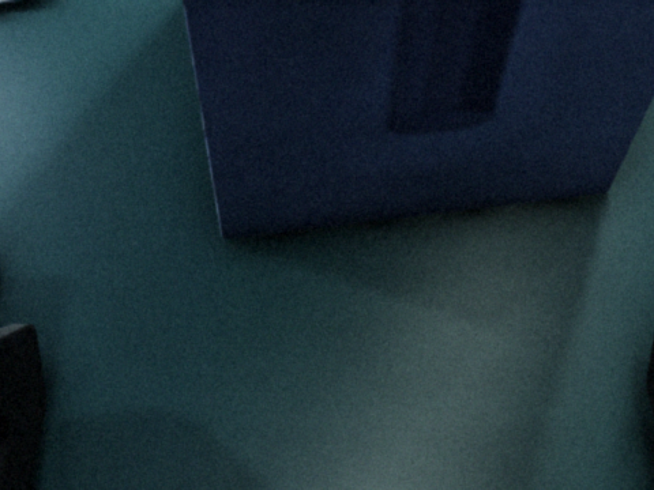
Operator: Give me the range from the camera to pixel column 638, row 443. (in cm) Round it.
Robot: 13 centimeters
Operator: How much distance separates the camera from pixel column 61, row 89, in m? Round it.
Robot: 0.17 meters
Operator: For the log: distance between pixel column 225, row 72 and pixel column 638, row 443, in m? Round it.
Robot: 0.08 meters
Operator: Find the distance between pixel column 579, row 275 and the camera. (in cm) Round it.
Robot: 15 centimeters
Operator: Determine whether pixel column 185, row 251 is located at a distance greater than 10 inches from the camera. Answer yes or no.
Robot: no
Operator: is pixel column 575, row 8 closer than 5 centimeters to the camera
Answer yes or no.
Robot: no
